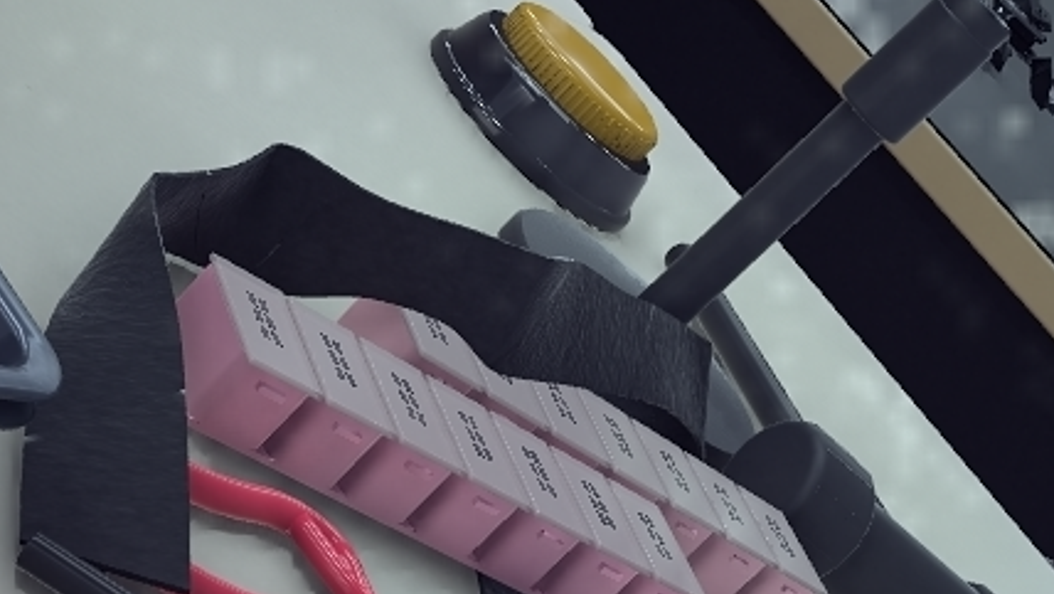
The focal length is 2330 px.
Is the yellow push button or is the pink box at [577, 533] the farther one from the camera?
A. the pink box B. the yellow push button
B.
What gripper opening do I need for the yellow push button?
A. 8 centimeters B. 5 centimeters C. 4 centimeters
A.
